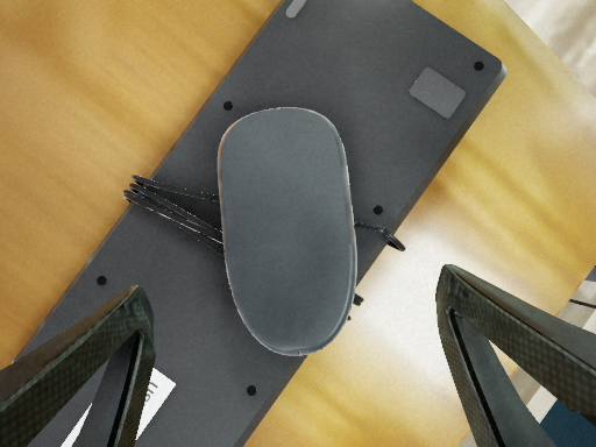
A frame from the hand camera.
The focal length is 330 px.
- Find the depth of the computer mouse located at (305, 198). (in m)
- ~0.141 m
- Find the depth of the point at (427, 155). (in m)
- ~0.174 m
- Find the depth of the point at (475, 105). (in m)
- ~0.175 m
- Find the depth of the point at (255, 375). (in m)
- ~0.170 m
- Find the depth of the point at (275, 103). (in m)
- ~0.177 m
